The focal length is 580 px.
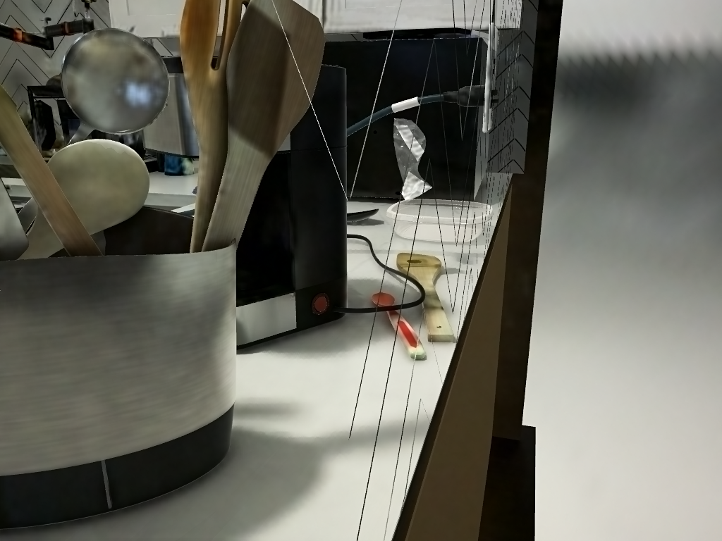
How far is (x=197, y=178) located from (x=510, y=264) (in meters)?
0.98

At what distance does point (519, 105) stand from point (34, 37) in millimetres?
1304

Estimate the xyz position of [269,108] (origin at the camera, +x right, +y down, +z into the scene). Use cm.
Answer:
(-5.6, -10.0, 36.0)

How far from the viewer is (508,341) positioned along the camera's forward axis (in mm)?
1921

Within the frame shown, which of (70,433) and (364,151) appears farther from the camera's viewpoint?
(364,151)

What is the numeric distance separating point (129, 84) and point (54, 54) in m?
2.04

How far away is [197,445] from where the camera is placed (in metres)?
0.34

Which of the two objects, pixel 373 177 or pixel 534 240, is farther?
pixel 534 240

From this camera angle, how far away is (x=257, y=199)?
0.63 metres

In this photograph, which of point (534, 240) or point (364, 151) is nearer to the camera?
point (364, 151)

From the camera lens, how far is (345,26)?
4.777 feet

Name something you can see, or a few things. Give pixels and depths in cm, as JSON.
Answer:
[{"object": "steel serving spoon", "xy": [118, 103], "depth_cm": 39.4}, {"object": "wooden turner", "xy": [252, 131], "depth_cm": 35.6}]

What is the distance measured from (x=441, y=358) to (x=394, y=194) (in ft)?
2.50

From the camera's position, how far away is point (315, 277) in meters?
0.57

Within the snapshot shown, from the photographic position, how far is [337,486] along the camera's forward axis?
1.149ft

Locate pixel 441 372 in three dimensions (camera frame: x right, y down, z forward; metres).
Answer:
(0.068, 0.087, 0.495)

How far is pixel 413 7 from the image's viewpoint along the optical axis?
1.40 meters

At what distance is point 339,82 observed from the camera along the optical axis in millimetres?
537
